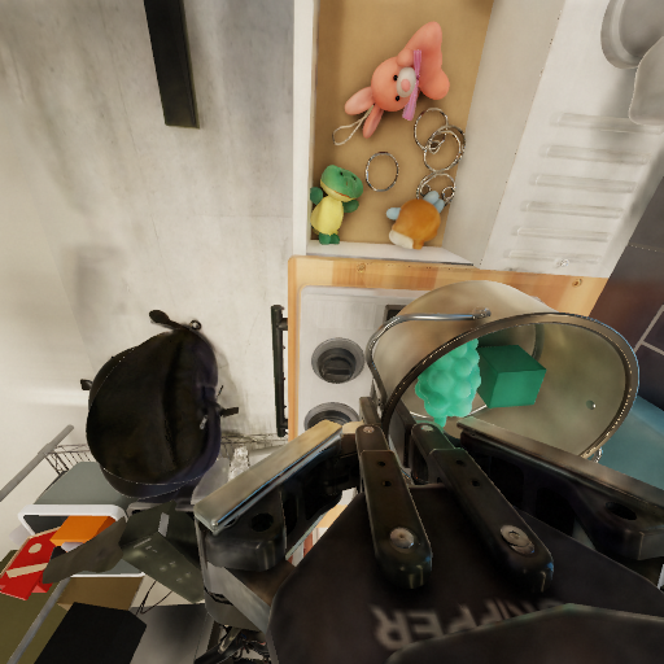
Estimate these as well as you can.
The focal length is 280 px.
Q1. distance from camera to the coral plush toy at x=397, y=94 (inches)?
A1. 9.2 in.

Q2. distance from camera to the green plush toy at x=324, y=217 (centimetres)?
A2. 27.1 cm.

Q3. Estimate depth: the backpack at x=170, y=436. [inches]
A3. 28.6 in.

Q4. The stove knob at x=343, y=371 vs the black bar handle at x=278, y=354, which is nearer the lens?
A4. The stove knob.

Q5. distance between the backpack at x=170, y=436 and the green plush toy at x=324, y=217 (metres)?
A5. 0.719 m.

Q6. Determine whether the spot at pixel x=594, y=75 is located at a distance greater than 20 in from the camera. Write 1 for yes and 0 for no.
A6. 0

